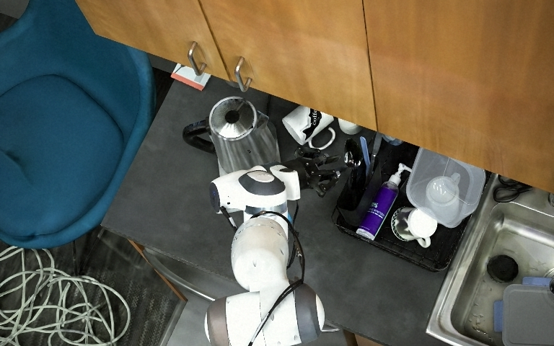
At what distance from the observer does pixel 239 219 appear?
2726mm

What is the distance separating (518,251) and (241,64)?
1003 mm

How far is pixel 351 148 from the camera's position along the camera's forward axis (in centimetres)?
254.3

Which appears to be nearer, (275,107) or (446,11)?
(446,11)

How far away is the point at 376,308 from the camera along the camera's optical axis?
8.508ft

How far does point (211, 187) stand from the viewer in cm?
230.0

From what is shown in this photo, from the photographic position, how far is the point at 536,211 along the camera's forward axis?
103.60 inches

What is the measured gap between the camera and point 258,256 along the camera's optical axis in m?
1.926

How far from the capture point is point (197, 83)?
2.880 m

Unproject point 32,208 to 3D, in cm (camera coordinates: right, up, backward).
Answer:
(-76.7, -11.2, -331.8)

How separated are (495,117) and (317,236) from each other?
0.869 m

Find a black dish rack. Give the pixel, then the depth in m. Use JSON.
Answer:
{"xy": [371, 241], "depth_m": 2.570}

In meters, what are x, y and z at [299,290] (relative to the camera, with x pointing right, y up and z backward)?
(0.041, -0.214, -1.912)

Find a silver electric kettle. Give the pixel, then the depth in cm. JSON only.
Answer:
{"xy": [247, 126], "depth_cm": 255.4}

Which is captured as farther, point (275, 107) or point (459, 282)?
point (275, 107)

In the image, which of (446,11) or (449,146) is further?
(449,146)

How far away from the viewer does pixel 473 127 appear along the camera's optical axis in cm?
198.3

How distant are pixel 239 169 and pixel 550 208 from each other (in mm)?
785

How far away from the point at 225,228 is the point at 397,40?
1057 millimetres

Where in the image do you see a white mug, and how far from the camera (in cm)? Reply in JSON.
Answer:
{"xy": [303, 130], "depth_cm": 270.8}
